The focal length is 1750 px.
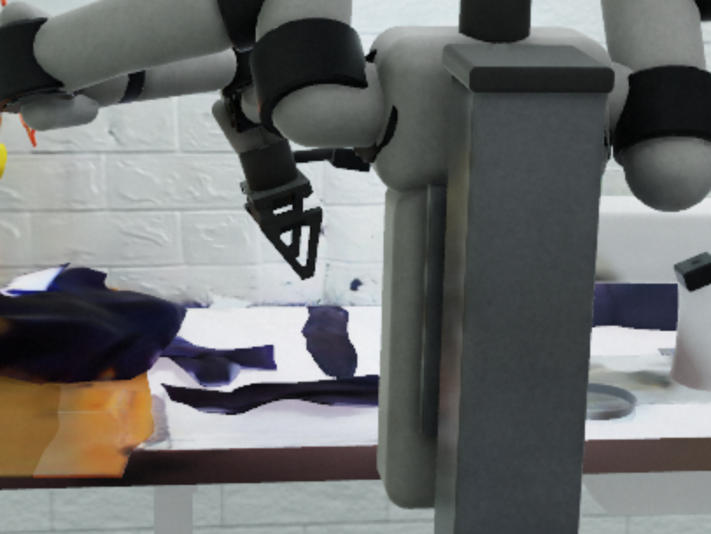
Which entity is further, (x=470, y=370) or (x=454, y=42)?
(x=454, y=42)

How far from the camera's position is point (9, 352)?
6.637 ft

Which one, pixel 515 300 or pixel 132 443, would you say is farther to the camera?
pixel 132 443

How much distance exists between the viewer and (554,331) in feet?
4.432

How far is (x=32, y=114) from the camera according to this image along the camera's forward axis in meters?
1.556

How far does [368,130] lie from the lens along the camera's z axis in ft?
4.758

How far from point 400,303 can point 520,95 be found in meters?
0.254

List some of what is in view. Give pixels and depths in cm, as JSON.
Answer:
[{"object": "dark fabric strip", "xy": [225, 368], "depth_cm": 206.1}]

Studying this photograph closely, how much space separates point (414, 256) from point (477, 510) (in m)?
0.222

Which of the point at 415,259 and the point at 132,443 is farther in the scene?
the point at 132,443

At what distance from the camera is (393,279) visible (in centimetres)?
148.2

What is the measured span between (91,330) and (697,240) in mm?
707

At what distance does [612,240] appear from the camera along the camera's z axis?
1992 millimetres

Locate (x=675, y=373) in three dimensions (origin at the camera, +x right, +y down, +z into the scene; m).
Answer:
(0.382, 0.128, 2.091)

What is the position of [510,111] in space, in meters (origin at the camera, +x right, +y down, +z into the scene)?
(0.115, -0.115, 1.301)

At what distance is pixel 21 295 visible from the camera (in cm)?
218.8

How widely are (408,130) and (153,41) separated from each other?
0.239 metres

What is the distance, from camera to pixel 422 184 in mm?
1459
